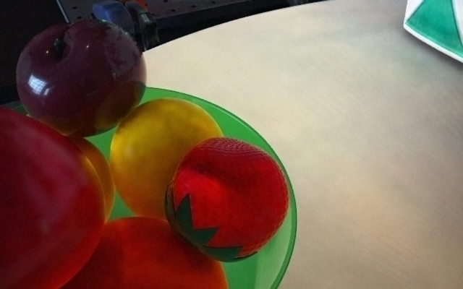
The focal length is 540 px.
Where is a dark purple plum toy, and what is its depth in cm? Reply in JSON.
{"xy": [69, 60], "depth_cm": 21.2}
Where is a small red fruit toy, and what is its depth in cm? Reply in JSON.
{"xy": [215, 191], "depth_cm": 18.5}
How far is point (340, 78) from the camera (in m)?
0.425
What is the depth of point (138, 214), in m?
0.237
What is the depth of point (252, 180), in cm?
19.1
